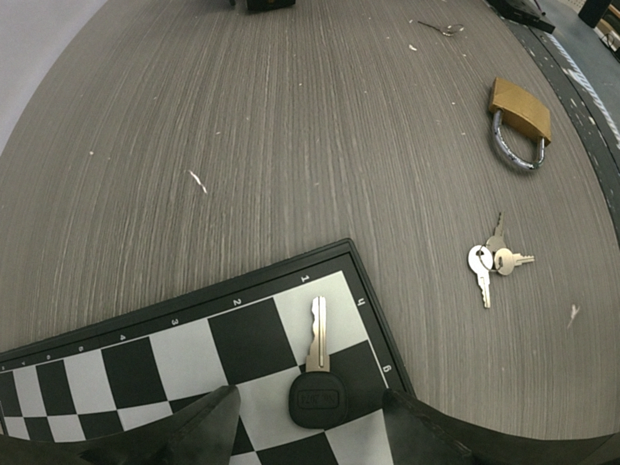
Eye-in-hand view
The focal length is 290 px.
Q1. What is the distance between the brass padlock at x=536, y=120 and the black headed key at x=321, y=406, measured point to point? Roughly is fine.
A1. 0.27 m

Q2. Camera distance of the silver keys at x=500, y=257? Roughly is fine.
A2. 0.16 m

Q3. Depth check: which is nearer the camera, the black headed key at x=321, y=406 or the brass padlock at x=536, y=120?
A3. The black headed key

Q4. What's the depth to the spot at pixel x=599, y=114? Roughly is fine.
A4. 0.22 m

